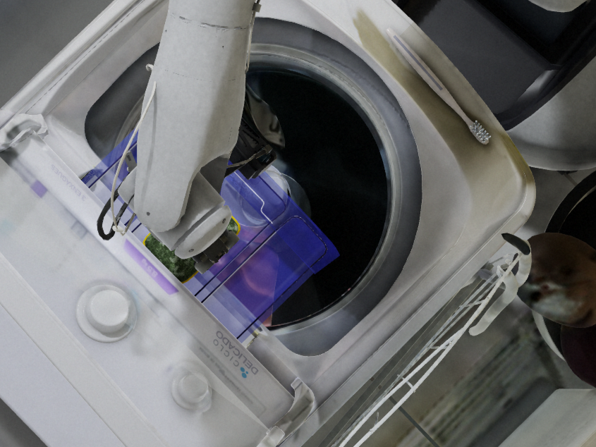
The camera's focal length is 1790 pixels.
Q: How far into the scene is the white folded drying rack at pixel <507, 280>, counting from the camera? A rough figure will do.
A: 210 centimetres
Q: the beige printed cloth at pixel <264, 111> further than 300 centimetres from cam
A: no
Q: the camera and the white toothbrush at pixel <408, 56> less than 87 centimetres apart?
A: no
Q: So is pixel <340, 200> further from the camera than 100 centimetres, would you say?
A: yes
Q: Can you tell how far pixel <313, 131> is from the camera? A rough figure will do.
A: 254 centimetres
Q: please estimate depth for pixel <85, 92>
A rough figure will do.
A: 218 centimetres
